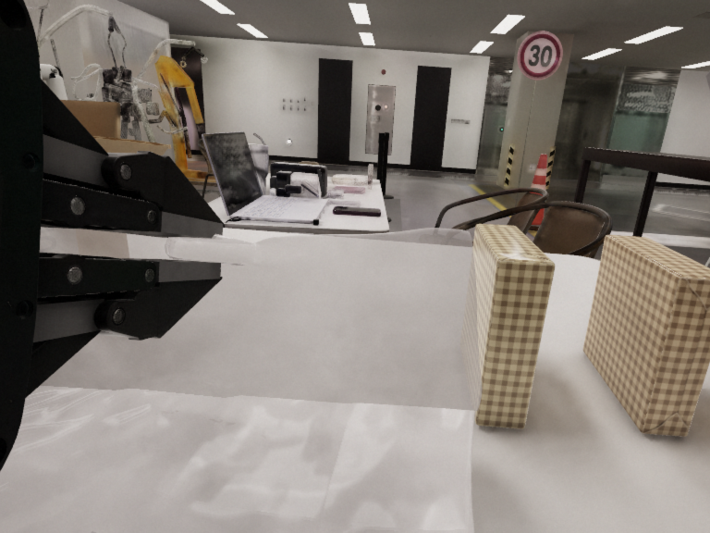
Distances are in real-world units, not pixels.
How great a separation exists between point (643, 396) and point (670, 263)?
8.1 centimetres

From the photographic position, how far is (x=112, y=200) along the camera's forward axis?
11.1cm

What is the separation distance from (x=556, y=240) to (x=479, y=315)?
1481 millimetres

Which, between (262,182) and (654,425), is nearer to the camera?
(654,425)

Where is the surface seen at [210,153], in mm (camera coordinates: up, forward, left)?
(304, 1177, 383)

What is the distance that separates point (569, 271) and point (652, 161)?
1.079m

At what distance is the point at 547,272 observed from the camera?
21.6cm

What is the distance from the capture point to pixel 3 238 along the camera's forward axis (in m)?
0.071

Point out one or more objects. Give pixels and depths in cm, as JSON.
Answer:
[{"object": "plaid box", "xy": [666, 343], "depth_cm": 22.5}, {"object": "laptop", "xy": [252, 206], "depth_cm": 135.5}]

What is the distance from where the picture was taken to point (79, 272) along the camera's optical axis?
10.2cm

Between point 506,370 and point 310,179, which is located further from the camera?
point 310,179

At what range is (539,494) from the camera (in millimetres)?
202

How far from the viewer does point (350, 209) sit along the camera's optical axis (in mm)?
1393

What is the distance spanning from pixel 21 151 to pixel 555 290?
503mm

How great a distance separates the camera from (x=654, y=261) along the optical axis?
24.1cm

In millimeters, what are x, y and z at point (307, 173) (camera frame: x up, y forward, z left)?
(345, 1598, 172)

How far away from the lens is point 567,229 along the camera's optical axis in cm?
153.4
